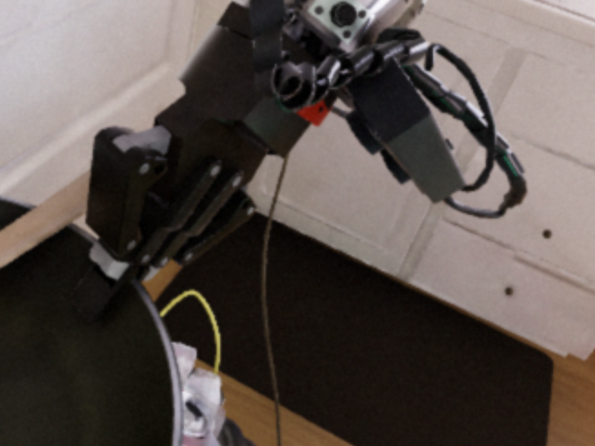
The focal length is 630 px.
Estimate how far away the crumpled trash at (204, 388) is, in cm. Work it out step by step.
Real size: about 5.7 cm
Endpoints: (193, 371), (225, 419)
Size in pixels = sqrt((225 - 193)^2 + (419 - 371)^2) = 58 px
Depth = focal length * real size / size in pixels = 630 * 5.7 / 58 = 61.9 cm
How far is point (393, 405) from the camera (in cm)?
147.5
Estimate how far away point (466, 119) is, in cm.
32.6
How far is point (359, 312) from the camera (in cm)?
168.0
